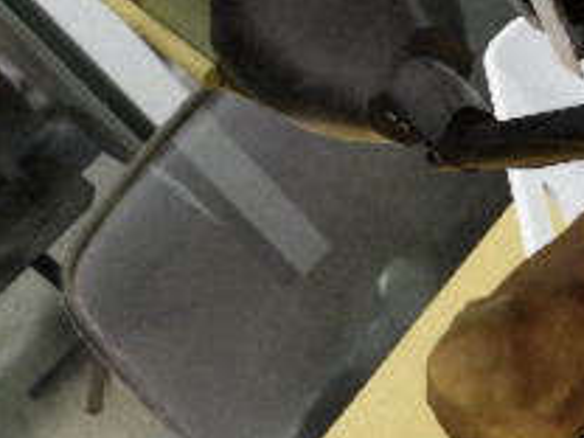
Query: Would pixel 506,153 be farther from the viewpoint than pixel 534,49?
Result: no
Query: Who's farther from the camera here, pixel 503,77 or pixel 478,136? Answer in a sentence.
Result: Given pixel 503,77 and pixel 478,136, the farther one from the lens is pixel 503,77.
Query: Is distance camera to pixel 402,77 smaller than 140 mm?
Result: yes
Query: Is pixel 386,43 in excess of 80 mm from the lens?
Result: yes
